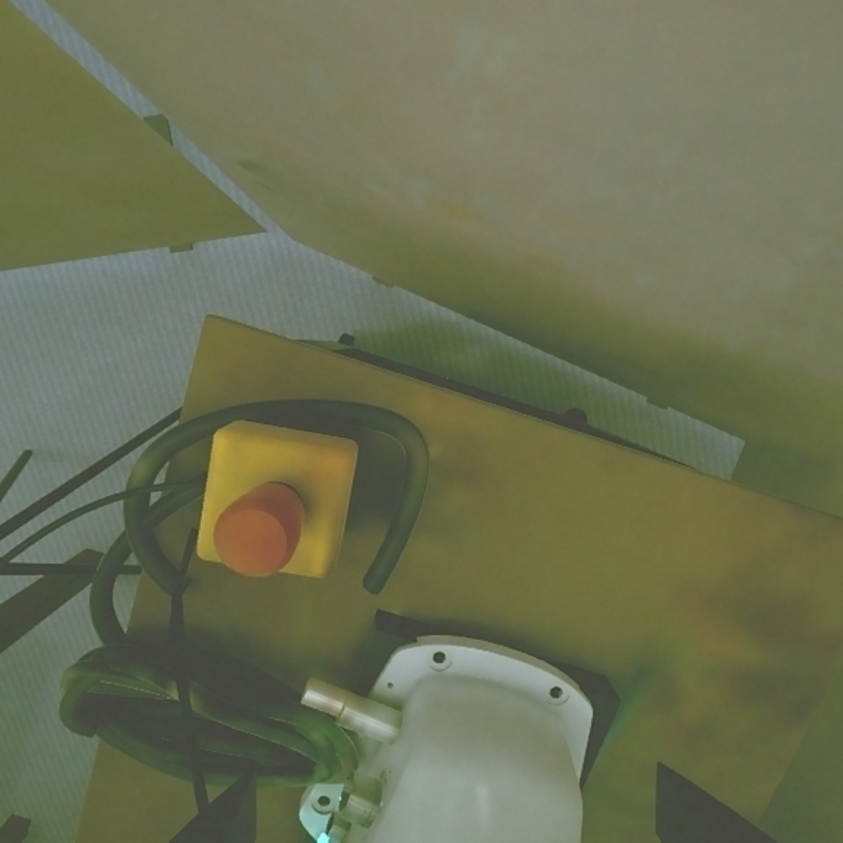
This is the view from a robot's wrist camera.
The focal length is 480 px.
[INFO] the emergency stop button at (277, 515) fingertip range: 5.1 inches
[INFO] the spot at (450, 653) fingertip range: 8.6 inches
[INFO] the spot at (747, 303) fingertip range: 11.0 inches
[INFO] the spot at (343, 685) fingertip range: 10.6 inches
